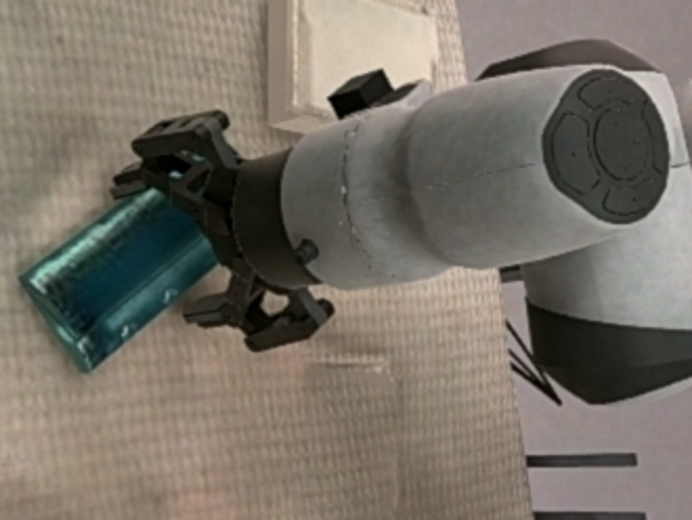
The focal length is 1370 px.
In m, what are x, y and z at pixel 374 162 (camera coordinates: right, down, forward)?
(0.013, -0.046, 0.648)

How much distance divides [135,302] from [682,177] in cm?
31.8

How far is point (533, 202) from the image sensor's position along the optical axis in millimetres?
588

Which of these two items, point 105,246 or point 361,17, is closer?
point 105,246

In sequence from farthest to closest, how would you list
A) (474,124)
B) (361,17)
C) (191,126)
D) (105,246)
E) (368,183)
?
(361,17) > (105,246) > (191,126) > (368,183) > (474,124)

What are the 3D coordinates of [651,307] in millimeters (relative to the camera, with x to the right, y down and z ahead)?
(147, 22, 666)

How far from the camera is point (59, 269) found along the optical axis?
0.772 m

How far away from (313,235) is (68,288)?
0.557 feet

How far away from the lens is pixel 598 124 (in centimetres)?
58.8

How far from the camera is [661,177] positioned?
0.609 m

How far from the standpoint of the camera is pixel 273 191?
704 millimetres

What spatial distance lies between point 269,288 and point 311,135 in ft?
0.370

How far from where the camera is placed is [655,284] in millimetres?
666

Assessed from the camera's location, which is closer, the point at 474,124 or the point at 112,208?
the point at 474,124

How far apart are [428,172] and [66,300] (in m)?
0.252

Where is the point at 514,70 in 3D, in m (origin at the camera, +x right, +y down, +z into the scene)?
(0.082, -0.092, 0.663)

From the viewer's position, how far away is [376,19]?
94.8 centimetres

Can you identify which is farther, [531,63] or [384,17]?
[384,17]

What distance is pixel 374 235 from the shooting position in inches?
25.71

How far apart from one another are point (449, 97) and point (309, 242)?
0.106 meters

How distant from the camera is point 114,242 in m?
0.797

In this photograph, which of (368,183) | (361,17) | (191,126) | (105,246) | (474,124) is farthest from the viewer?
(361,17)

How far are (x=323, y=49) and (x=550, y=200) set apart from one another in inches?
14.12
